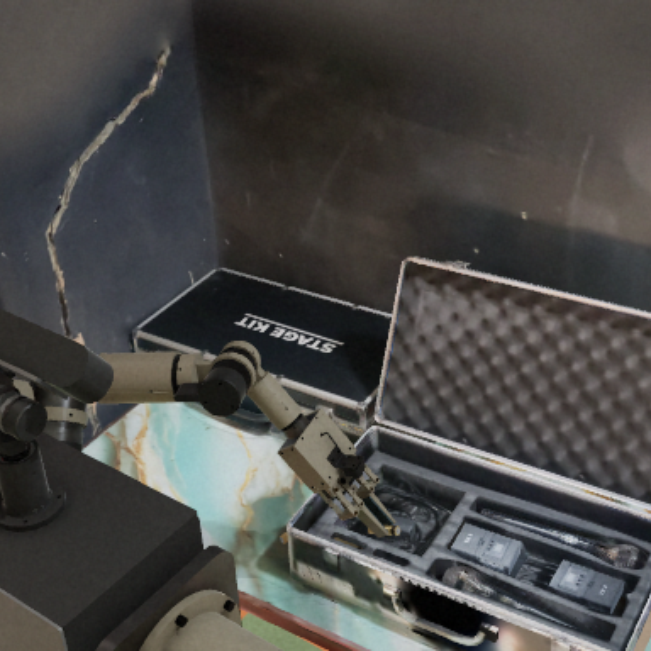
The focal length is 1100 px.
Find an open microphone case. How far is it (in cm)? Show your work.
Position in the image: (455, 361)
Endpoints: (526, 469), (571, 293)
Apparent size = √((571 - 526)² + (469 - 293)²) = 182 px
True size ≈ 28.0 cm
Distance from the camera = focal length · true size / apparent size = 1100 · 28.0 / 182 = 169.2 cm
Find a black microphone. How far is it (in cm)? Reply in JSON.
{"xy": [621, 553], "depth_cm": 157.8}
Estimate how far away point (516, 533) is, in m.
1.633
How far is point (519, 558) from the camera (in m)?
1.653
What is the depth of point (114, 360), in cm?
149.1
